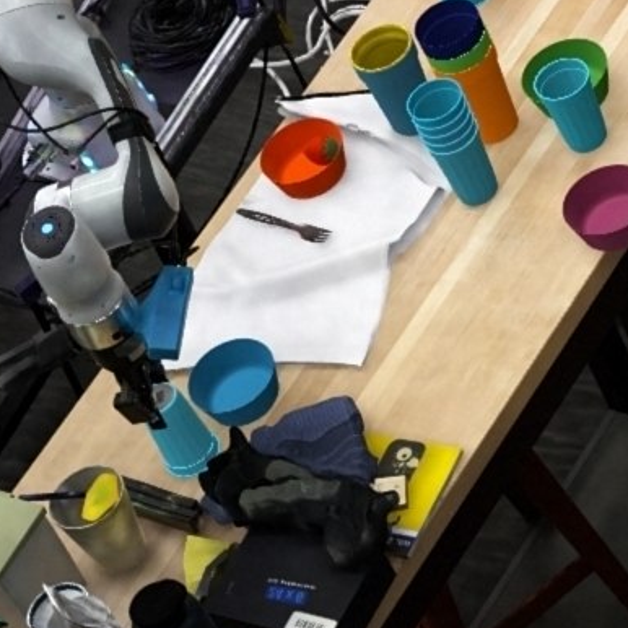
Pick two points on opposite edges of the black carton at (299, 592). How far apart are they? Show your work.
Physical size ≈ 22.4 cm
Edge pixels: (205, 568), (375, 612)
Apparent size = sqrt((375 - 205)^2 + (612 - 568)^2) = 176 px
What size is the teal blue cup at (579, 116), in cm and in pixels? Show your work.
Physical size ≈ 13.0 cm
Edge pixels: (552, 61), (596, 149)
Apparent size = sqrt((596 - 552)^2 + (149 - 61)^2) = 98 px
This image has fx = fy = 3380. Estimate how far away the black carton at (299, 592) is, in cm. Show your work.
Depth = focal length * physical size / apparent size = 3380 * 22.4 / 176 = 430.2 cm
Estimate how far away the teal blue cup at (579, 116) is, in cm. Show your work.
Depth = focal length * physical size / apparent size = 3380 * 13.0 / 98 = 448.4 cm
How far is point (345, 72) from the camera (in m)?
4.703
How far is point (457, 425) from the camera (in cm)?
420.0
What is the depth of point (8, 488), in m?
5.865
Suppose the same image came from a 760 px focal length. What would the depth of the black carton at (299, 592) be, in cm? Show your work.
Depth = focal length * physical size / apparent size = 760 * 22.4 / 176 = 96.7 cm
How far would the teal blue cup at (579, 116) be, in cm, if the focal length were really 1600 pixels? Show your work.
Depth = focal length * physical size / apparent size = 1600 * 13.0 / 98 = 212.2 cm
